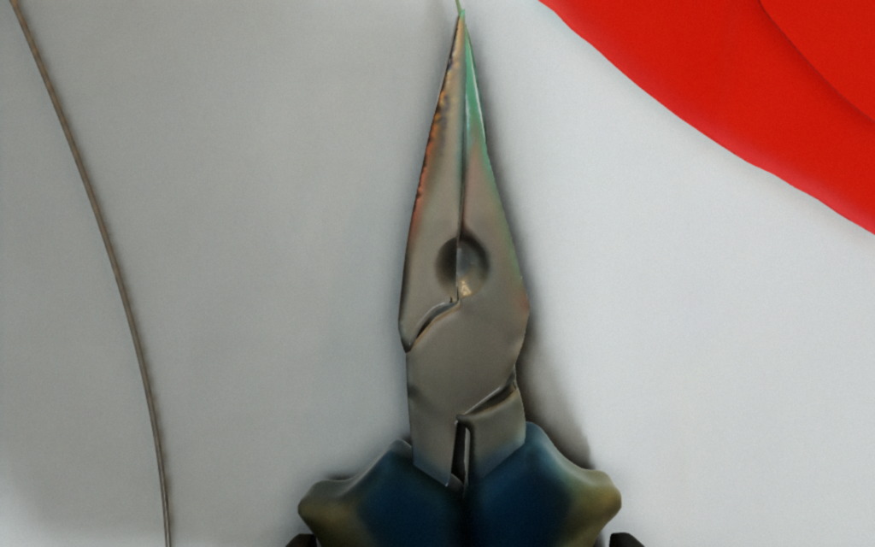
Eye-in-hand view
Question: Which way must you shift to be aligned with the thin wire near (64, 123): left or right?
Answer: Looks like left.

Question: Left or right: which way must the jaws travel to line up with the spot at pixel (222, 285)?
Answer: I'd say left.

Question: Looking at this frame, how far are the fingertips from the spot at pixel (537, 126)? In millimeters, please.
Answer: It measures 73 mm.

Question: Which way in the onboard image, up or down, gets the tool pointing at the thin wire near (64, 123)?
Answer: Up.

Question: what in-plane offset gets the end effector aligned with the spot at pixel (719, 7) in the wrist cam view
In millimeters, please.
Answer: Translate 41 mm right and 85 mm up.

